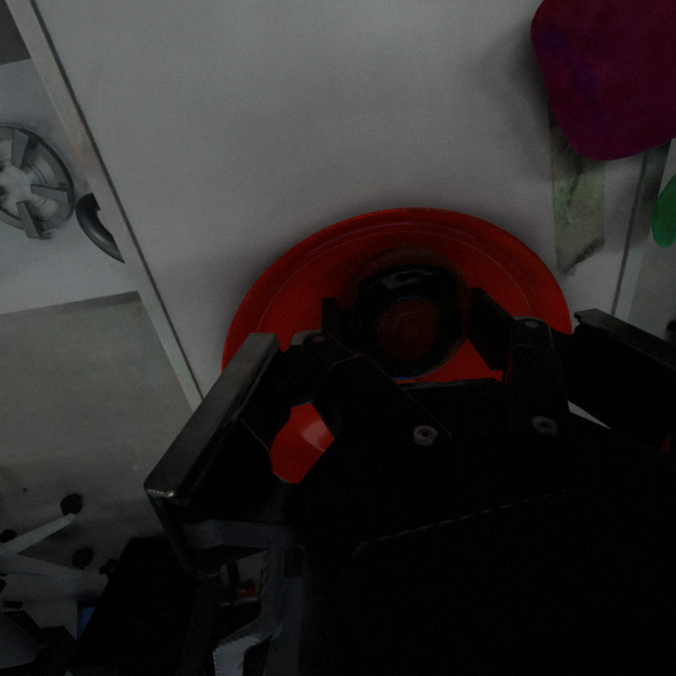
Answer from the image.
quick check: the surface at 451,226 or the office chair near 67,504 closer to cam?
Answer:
the surface at 451,226
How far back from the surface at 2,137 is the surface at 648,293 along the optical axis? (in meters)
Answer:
around 0.636m
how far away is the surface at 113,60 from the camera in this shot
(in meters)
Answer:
around 0.138m
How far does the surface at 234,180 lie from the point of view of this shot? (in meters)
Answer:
around 0.159m
